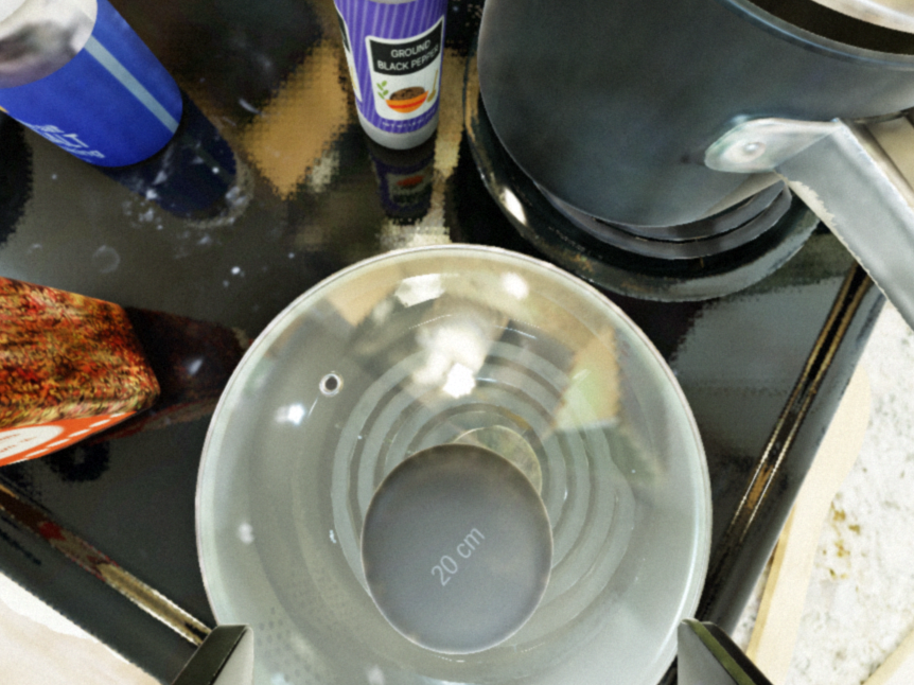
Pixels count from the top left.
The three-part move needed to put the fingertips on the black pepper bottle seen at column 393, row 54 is 2.4cm left, 16.9cm up and 6.3cm forward.
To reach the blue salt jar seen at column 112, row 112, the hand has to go left.
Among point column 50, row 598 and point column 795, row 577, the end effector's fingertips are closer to point column 50, row 598.
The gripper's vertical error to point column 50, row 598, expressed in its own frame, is 5.8cm down.
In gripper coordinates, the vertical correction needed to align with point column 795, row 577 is 10.3cm down.
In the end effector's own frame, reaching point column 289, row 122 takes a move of 9.0cm left, 17.5cm up and 12.2cm forward.
